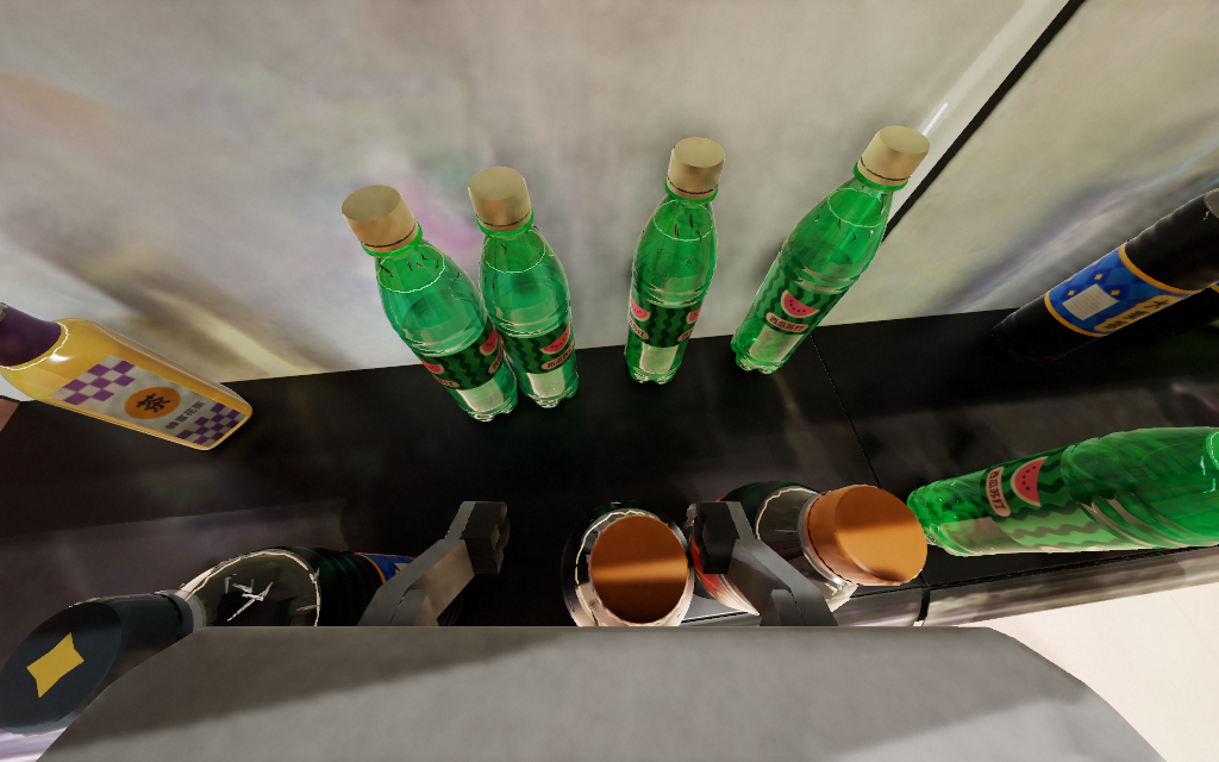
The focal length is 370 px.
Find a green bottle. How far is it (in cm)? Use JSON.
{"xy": [531, 333], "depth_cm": 26.2}
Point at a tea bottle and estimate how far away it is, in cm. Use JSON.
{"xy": [106, 361], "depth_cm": 26.6}
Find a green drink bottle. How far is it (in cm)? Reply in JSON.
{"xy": [1182, 503], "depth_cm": 17.9}
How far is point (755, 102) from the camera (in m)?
0.215
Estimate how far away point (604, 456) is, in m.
0.365
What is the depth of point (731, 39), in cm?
18.7
